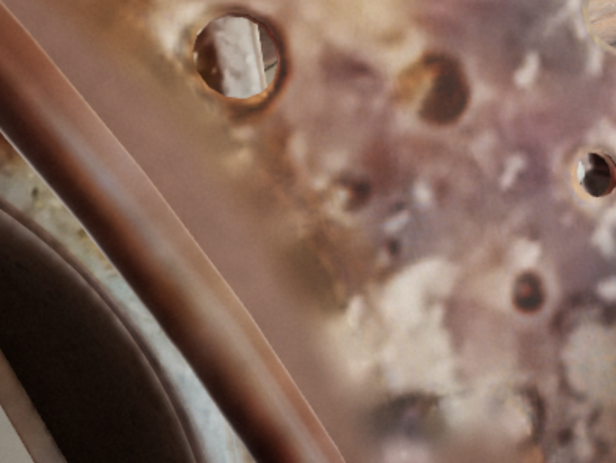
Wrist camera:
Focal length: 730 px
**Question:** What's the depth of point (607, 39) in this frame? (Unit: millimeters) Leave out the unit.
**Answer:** 997

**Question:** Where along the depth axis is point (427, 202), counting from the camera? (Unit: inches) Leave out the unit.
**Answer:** 4.1

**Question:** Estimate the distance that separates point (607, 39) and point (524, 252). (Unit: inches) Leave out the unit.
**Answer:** 39.4

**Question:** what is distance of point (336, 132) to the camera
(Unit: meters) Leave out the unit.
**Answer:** 0.100

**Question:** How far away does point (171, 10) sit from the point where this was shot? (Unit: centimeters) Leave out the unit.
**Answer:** 9.5

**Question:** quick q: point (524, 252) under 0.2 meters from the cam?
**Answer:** yes

